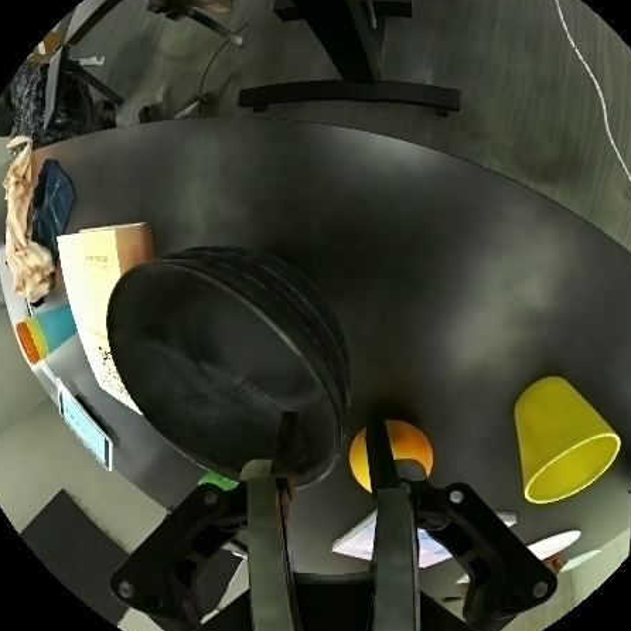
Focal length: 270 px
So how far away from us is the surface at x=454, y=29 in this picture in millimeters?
It's about 440 millimeters away.
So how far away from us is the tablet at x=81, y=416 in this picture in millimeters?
It's about 520 millimeters away.
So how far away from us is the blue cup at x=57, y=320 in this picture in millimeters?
It's about 315 millimeters away.
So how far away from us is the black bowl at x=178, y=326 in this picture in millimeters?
It's about 190 millimeters away.
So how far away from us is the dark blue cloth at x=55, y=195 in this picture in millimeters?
It's about 246 millimeters away.
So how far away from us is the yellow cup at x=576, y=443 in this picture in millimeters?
It's about 90 millimeters away.
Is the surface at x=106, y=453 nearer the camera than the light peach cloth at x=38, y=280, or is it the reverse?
The light peach cloth at x=38, y=280, by the look of it.
